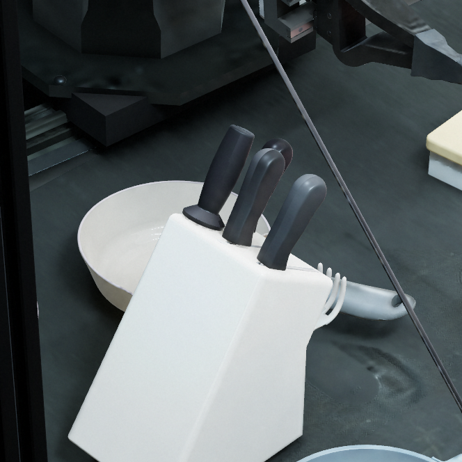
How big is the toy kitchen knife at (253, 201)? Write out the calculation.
True size ≈ 5.3 cm
Endpoints: (236, 244), (274, 149)
Apparent size = √((274 - 236)² + (244 - 149)²) = 102 px
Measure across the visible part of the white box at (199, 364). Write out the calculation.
True size ≈ 11.3 cm
Endpoints: (117, 327), (303, 413)
Apparent size = √((303 - 117)² + (413 - 327)²) = 205 px
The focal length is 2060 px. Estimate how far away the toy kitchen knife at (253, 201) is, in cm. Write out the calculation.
Distance = focal length · true size / apparent size = 2060 · 5.3 / 102 = 107.0 cm
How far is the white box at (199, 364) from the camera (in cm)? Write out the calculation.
Distance = focal length · true size / apparent size = 2060 · 11.3 / 205 = 113.6 cm
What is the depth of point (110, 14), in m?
1.335
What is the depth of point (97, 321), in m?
1.217
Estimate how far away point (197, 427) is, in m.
1.060
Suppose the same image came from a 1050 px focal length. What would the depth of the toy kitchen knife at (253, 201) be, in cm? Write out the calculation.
Distance = focal length · true size / apparent size = 1050 · 5.3 / 102 = 54.6 cm
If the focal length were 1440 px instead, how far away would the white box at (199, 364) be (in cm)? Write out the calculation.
Distance = focal length · true size / apparent size = 1440 · 11.3 / 205 = 79.4 cm
